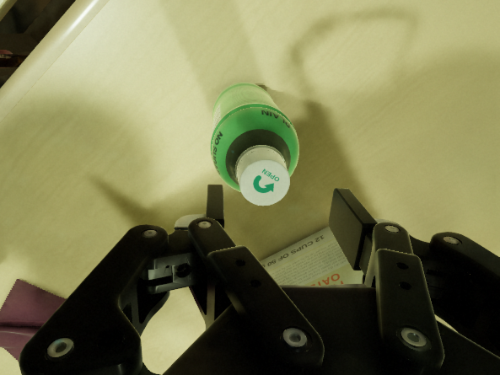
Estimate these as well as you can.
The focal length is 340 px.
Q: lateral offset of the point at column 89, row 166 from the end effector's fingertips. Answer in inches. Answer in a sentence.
The off-center distance of the point at column 89, row 166 from the gripper centerline is 7.2 inches left.
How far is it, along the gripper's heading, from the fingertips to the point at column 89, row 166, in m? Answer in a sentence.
Projected onto the approach axis, the distance from the fingertips to the point at column 89, row 166 comes to 0.235 meters.
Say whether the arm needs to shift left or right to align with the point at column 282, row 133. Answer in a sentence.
To line up with the point at column 282, row 133, the gripper must shift right.
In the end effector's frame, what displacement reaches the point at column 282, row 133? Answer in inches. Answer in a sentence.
The hand-frame displacement from the fingertips to the point at column 282, row 133 is 0.6 inches right, 0.6 inches up and 2.7 inches forward.
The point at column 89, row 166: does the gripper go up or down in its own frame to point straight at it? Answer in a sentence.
In the gripper's own frame, the vertical direction toward the point at column 89, row 166 is down.
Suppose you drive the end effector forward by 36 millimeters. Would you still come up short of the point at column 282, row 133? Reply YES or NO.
YES.
